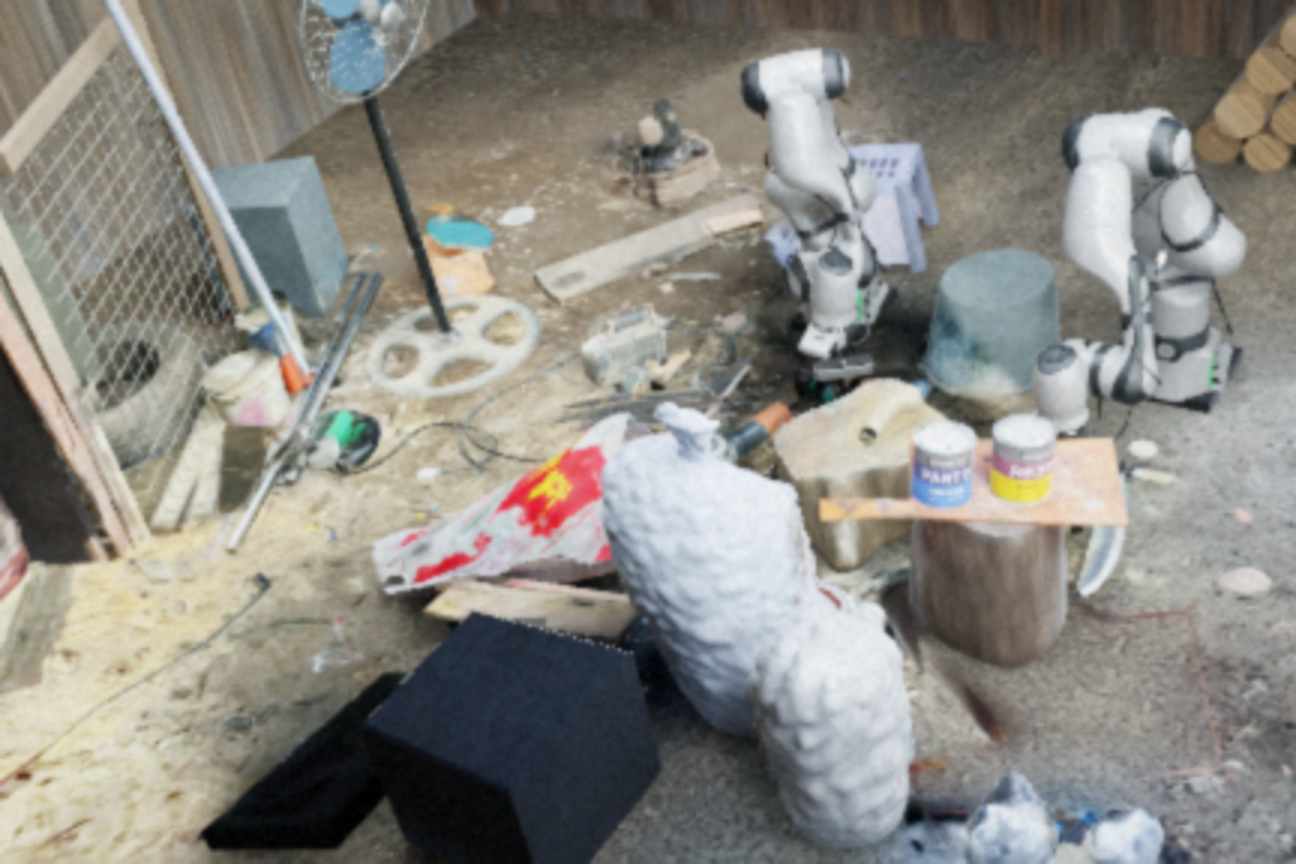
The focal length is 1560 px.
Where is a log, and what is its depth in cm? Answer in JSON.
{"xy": [991, 580], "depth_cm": 252.9}
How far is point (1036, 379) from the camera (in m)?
2.697
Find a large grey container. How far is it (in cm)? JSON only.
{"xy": [970, 328], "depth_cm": 319.9}
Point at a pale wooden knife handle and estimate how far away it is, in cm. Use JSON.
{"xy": [898, 400], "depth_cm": 293.5}
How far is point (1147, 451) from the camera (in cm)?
299.7
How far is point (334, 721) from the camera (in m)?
2.793
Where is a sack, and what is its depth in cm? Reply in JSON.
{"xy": [742, 580], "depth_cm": 242.0}
